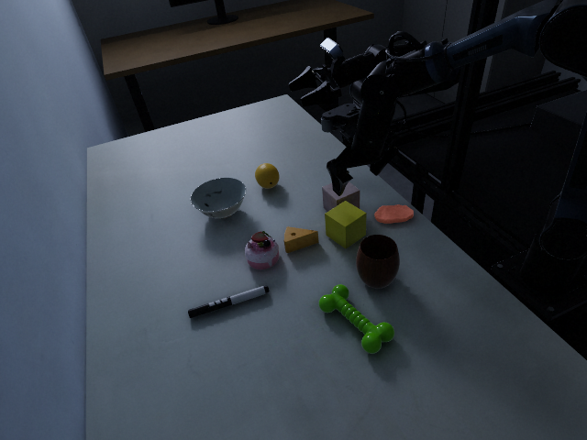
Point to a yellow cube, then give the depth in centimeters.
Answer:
(344,225), 74.9 centimeters

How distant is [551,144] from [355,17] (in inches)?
60.17

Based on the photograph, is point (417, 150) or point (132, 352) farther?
point (417, 150)

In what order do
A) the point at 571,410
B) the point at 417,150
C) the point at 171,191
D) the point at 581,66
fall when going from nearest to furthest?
the point at 581,66 < the point at 571,410 < the point at 171,191 < the point at 417,150

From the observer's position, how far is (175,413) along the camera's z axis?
565 mm

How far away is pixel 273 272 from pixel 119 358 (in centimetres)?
30.3

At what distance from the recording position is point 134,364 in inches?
24.95

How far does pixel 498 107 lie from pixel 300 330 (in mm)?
966

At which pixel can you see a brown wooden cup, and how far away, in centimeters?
(373,272), 65.7 centimeters

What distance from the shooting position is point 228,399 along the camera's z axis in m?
0.574

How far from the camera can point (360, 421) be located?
531 mm

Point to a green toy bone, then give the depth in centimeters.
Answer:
(386,330), 60.0 centimeters

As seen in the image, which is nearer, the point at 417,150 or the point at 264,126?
the point at 417,150

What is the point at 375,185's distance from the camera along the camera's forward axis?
3.070 ft

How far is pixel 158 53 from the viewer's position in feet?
6.699

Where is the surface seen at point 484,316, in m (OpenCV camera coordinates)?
(0.313, 0.159, 0.634)

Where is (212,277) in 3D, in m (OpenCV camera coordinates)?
(-0.160, 0.113, 0.763)

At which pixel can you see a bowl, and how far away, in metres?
(224, 202), 0.929 metres

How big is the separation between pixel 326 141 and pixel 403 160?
224 mm

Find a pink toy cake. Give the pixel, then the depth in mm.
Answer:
(257, 251), 751 mm

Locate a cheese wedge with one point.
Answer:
(294,241)

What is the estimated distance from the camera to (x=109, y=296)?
75.2 centimetres

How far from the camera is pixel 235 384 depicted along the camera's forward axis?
59.0 centimetres
